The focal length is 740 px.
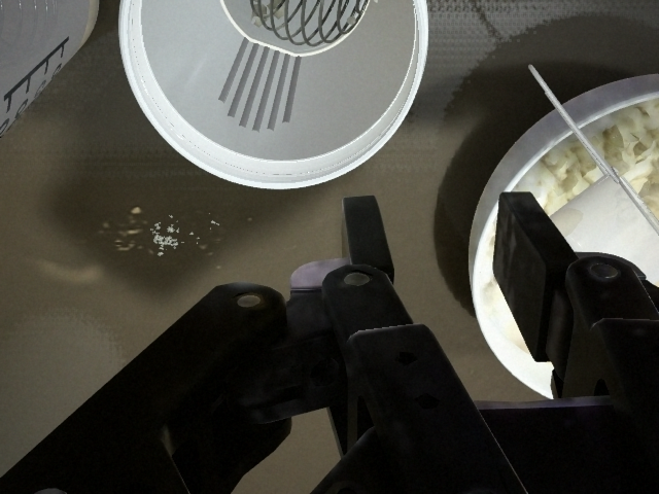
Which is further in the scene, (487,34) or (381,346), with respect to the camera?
(487,34)

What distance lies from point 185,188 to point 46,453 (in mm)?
297

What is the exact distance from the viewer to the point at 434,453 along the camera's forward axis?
0.081 metres

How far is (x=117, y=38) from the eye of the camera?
0.341m

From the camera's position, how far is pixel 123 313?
415 millimetres

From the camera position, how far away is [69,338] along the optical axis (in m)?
0.423

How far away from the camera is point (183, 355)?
0.106m

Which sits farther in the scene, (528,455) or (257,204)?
(257,204)

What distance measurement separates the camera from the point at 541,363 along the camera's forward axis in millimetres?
369

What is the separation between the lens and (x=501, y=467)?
7.9cm

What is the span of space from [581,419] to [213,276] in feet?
1.054

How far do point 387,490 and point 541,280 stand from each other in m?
0.066

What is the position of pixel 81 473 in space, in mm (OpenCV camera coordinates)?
(-29, 26, 85)

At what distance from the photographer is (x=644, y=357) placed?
0.097m

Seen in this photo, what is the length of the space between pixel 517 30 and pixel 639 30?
5.6cm

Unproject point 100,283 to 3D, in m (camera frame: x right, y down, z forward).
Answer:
(-0.126, 0.020, 0.406)

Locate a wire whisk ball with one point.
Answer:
[320,23]

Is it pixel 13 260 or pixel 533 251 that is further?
pixel 13 260
